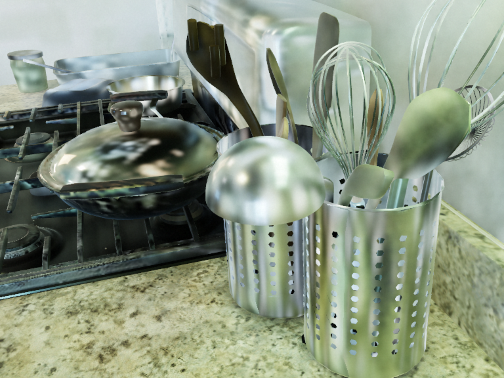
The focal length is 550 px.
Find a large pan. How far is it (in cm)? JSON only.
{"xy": [142, 202], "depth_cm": 69.8}
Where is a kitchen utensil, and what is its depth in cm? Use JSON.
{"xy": [448, 159], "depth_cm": 44.2}
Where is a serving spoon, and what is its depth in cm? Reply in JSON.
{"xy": [432, 126], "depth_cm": 35.0}
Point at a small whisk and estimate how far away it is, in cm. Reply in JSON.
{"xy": [349, 54], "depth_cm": 44.2}
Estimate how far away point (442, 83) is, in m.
0.455
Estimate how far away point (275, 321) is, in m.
0.588
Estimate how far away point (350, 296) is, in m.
0.466
